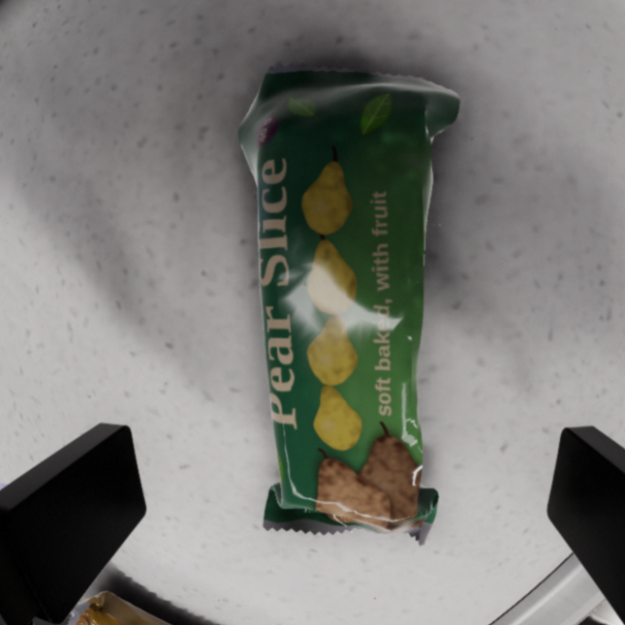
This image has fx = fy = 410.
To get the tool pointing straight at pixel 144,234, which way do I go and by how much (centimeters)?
left: 5.9; up: 5.1
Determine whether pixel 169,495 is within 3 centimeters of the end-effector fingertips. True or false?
False.
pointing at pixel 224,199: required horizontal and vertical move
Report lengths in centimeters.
left: 3.4; up: 5.9
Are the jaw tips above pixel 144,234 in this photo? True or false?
False.
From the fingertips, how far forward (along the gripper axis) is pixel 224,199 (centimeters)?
2.7
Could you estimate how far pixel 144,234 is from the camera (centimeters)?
10.6
